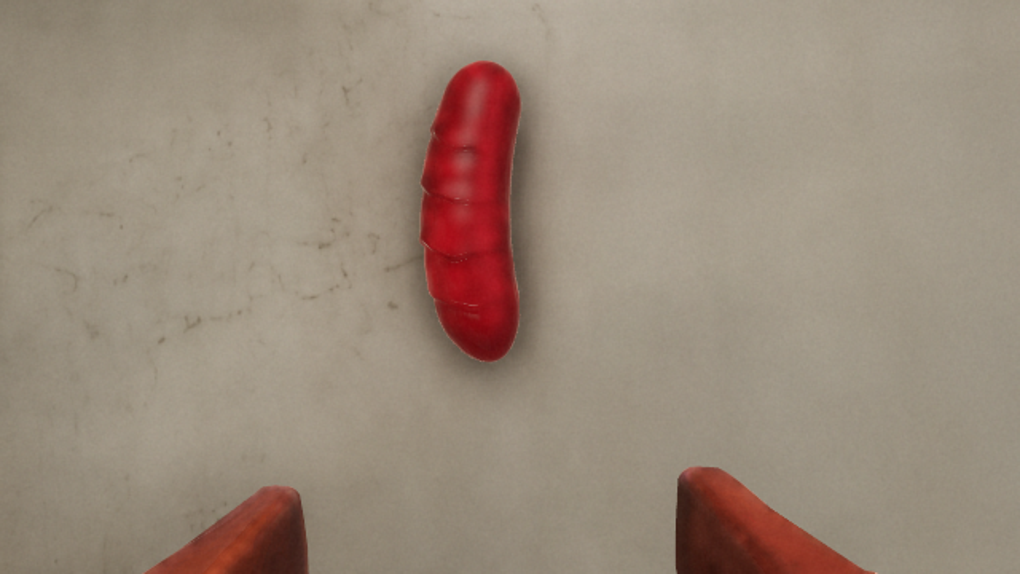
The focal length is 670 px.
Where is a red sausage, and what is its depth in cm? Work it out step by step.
Pixel: (462, 196)
Opposite edges: (468, 357), (470, 64)
Span in pixels = √((470 - 468)² + (357 - 64)²) = 293 px
True span ≈ 9.0 cm
Depth = focal length × true span / span in pixels = 670 × 9.0 / 293 = 20.6 cm
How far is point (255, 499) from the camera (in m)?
0.108
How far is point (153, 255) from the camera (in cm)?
21.9
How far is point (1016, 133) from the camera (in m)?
0.244
